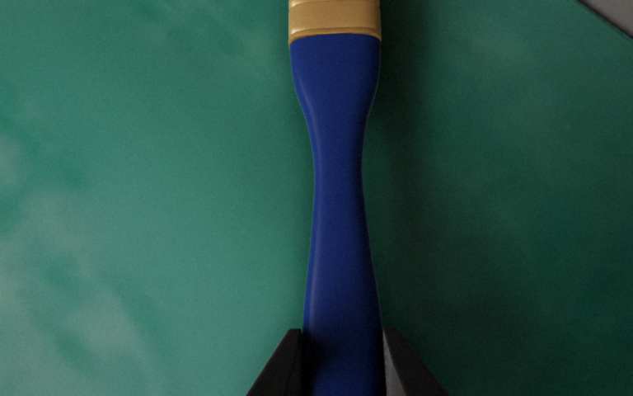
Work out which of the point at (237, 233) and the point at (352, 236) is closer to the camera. point at (352, 236)
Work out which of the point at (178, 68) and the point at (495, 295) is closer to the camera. point at (495, 295)
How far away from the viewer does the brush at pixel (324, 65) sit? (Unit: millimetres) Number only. 121
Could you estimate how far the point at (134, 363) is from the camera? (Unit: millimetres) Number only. 123
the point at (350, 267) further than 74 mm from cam yes
